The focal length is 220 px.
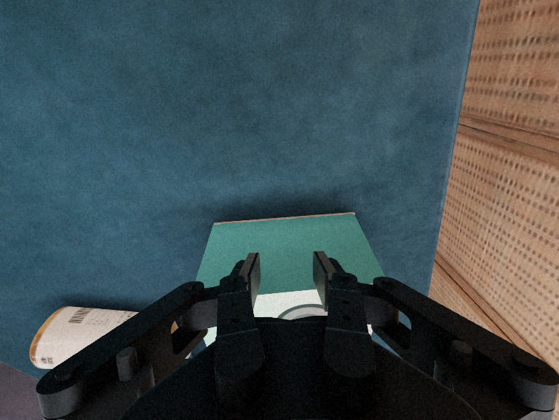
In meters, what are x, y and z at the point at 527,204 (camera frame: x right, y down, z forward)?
(0.536, -0.012, 0.485)

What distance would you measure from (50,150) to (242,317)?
0.813 ft

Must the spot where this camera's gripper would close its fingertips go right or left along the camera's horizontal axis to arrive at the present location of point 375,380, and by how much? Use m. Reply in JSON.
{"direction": "right", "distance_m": 0.020}

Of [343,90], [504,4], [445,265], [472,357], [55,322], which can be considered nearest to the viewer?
[472,357]

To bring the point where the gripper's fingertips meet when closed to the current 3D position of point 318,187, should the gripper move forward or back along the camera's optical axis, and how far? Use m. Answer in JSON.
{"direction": "forward", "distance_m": 0.095}

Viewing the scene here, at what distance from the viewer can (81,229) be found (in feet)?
0.810

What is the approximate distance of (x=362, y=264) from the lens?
20.0 centimetres

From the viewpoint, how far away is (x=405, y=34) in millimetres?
178

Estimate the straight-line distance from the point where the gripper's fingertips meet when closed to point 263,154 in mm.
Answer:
118

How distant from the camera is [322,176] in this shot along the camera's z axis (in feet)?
0.782

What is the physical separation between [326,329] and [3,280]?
1.361ft

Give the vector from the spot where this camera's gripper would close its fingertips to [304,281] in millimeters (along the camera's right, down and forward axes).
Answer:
(16, 20, 37)

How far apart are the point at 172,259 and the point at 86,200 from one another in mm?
108

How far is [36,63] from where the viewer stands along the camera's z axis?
0.550 feet

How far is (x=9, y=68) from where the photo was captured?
168mm

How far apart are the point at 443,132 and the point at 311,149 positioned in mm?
133

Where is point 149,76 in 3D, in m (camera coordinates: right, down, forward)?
(-0.103, -0.106, 0.178)

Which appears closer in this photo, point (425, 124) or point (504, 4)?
point (425, 124)

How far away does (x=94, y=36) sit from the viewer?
6.41 inches

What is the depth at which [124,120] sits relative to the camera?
0.635ft

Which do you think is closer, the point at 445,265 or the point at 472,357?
the point at 472,357

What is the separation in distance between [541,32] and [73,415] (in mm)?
689

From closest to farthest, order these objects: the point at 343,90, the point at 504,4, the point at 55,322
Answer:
the point at 343,90 < the point at 55,322 < the point at 504,4

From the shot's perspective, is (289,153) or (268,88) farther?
(289,153)

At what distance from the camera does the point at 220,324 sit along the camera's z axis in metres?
0.070

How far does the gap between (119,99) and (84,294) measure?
0.880ft

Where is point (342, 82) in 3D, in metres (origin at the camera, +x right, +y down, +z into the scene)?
(0.054, -0.109, 0.192)
